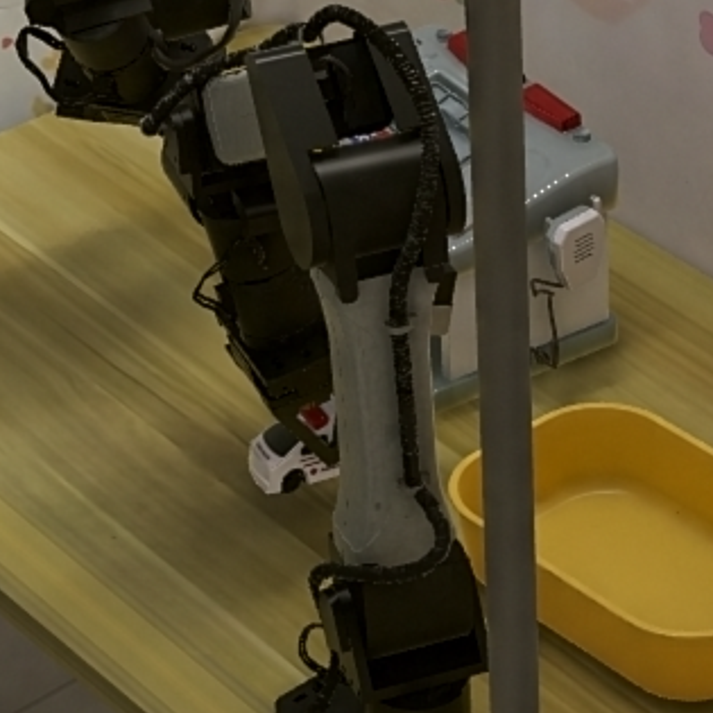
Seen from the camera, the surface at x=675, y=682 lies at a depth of 2.28 metres.
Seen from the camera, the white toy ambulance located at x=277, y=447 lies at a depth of 2.43 metres.
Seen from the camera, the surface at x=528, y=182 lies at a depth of 2.53 metres.
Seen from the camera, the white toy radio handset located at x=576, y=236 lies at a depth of 2.51 metres.
